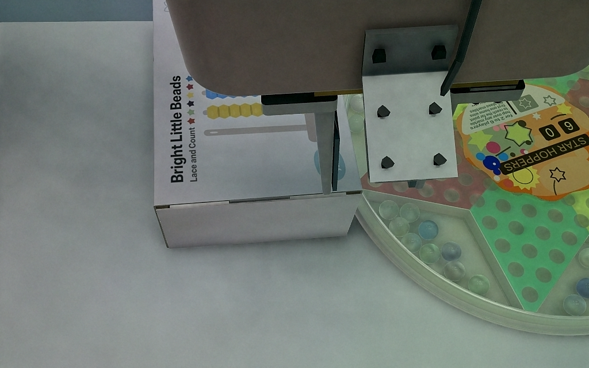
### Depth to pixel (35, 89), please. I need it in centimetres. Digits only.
46.9

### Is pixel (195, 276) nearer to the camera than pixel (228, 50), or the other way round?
pixel (228, 50)

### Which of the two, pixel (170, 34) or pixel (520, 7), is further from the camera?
pixel (170, 34)

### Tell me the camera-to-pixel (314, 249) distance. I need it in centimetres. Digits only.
41.1

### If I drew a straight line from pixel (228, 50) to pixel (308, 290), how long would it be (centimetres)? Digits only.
24.0

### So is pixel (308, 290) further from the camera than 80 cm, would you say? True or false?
false

